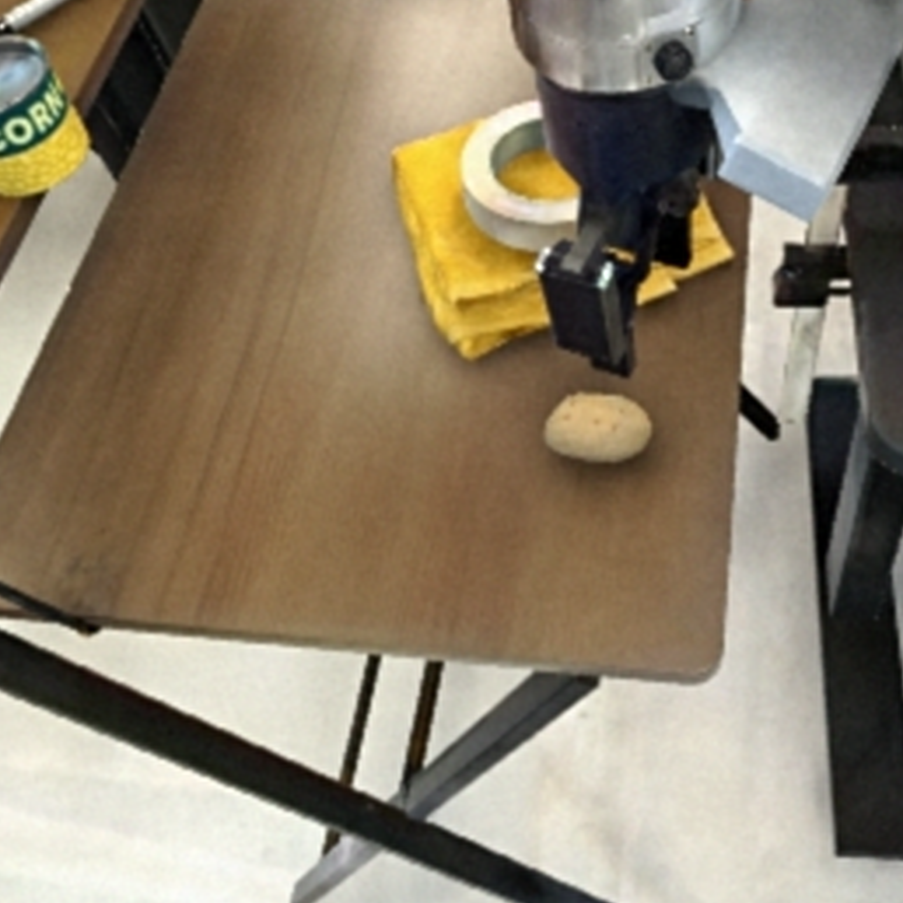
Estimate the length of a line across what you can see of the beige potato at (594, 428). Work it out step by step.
Actual span ≈ 5.6 cm
Opposite edges: (546, 428), (650, 428)
Apparent span = 650 - 546 = 104 px
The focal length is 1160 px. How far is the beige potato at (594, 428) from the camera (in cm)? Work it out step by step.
Distance = focal length · actual span / apparent span = 1160 · 5.6 / 104 = 62.5 cm
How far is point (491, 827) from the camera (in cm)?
125.7
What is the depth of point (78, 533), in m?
0.672
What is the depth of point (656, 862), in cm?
121.2
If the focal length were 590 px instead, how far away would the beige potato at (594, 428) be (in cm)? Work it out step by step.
Distance = focal length · actual span / apparent span = 590 · 5.6 / 104 = 31.8 cm
